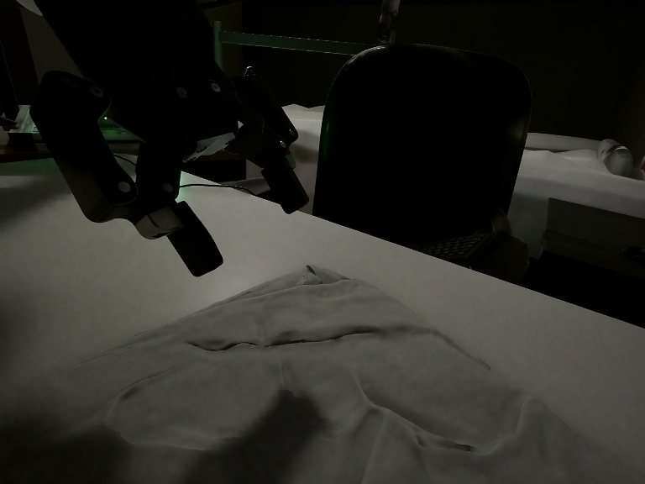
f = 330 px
Q: Is the surface at 0,160 further back in the scene than the surface at 527,104? (yes/no)
A: no
Q: As seen in the photo, which lies farther from the camera: the surface at 430,397 or the surface at 321,152?
A: the surface at 321,152
Q: How far off is the surface at 527,104 from the surface at 430,397? Round it. Say it as you would aloud.
A: thirty-two inches
